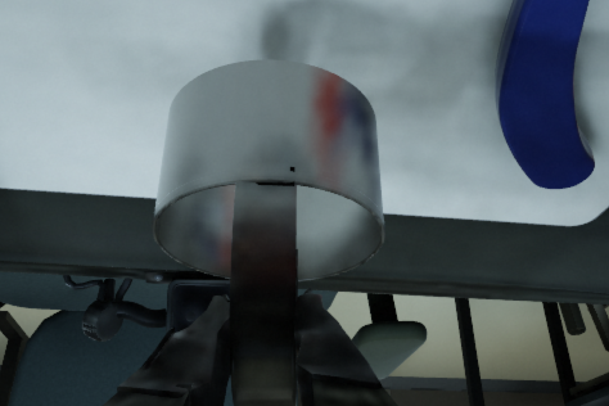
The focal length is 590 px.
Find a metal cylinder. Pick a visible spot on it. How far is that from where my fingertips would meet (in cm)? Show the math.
Where the fingertips would meet: pixel (266, 299), depth ≈ 12.2 cm
Metal cylinder: pixel (251, 219), depth ≈ 11.7 cm
Ahead = object depth - fingertip depth = 11.7 - 12.2 = -0.5 cm
Right of the fingertips ≈ -0.3 cm
Down from the fingertips ≈ -1.7 cm
Distance = √(ahead² + right² + down²) = √((-0.5)² + (-0.3)² + (-1.7)²) = 1.8 cm
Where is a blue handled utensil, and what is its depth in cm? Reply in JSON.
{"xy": [544, 91], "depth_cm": 20.1}
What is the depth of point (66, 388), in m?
0.888
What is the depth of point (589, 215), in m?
0.304
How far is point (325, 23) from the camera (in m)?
0.191
